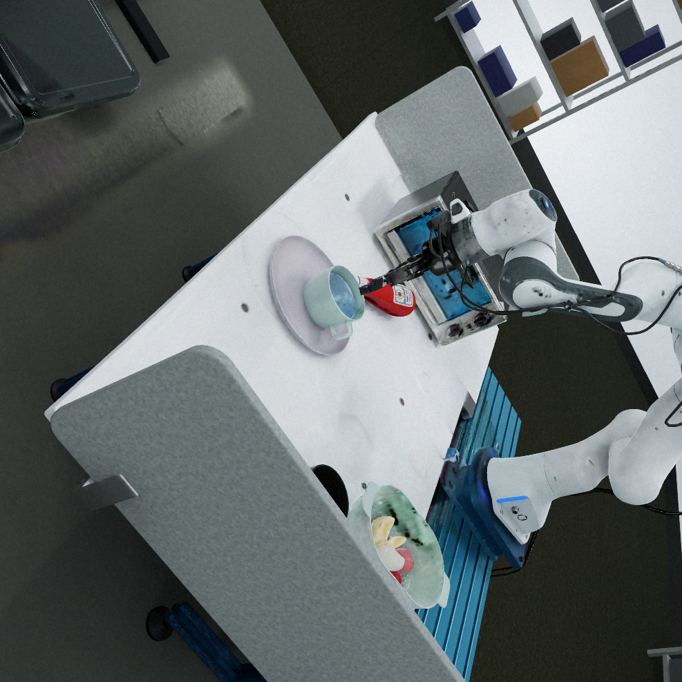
Give me the depth of the pale lilac plate at pixel (x=295, y=262). Round it. 1.6 m
Distance of the surface at (x=294, y=545) from the lens? Round it. 0.9 m
What's the distance from my viewpoint to the green cup at pixel (x=316, y=297)? Round it. 1.5 m
For this image, determine the depth of the surface at (x=622, y=294). Round it. 1.3 m
Can you tell how far the surface at (x=216, y=402) is from the camera? Round it. 0.8 m
Tell me: the surface at (x=314, y=485) or the surface at (x=63, y=385), which is nearer the camera? the surface at (x=314, y=485)
what's the real distance the green cup at pixel (x=316, y=297) to the surface at (x=622, y=294)
Round it. 0.6 m
Give the depth of the surface at (x=660, y=407) relative to the camera. Round it. 1.5 m
